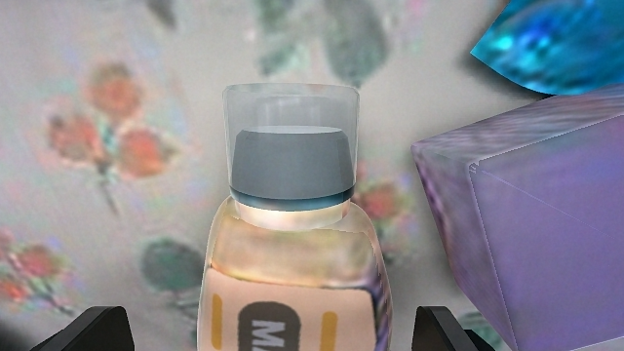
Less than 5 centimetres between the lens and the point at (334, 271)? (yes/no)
no
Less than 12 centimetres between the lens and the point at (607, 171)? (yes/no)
yes
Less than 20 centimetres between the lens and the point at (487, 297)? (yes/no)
yes
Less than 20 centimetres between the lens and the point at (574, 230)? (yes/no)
yes
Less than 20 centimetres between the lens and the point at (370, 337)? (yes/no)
yes
